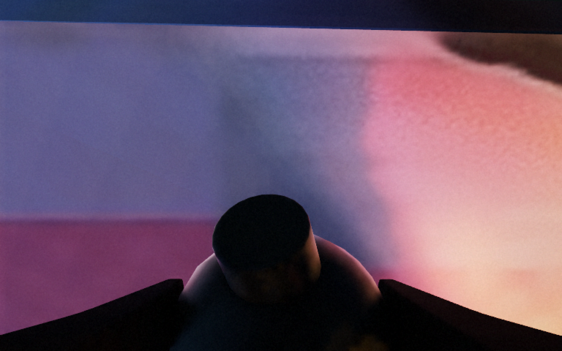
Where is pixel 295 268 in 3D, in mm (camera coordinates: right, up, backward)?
(2, -13, -78)

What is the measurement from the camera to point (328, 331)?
81 millimetres

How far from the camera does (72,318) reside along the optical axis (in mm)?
69

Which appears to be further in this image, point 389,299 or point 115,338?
point 389,299

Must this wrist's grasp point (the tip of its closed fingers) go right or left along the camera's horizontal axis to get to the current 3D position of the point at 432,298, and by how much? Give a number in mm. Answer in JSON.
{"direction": "right", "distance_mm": 22}

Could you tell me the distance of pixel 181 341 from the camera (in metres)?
0.086

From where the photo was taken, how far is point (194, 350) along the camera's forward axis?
0.083 metres

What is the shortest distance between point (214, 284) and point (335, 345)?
0.066ft

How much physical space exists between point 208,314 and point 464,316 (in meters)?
0.036

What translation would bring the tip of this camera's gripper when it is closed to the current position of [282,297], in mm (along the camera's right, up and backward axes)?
(0, 8, 28)

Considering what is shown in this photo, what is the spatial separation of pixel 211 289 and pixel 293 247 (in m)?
0.017

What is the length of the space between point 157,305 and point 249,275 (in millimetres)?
17

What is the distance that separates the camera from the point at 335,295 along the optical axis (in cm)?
8.4

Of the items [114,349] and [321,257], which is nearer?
[114,349]

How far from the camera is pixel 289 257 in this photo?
0.076 meters

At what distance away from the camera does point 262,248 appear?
78mm

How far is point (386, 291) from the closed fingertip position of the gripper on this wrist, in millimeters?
22

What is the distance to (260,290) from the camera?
0.258 ft

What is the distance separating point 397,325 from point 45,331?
51 mm

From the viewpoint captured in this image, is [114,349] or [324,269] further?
[324,269]

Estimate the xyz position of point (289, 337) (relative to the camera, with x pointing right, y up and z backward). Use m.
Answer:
(0.001, -0.023, -0.079)

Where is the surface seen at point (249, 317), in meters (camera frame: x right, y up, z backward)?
(-0.005, -0.020, -0.081)

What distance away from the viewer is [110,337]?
0.065 meters
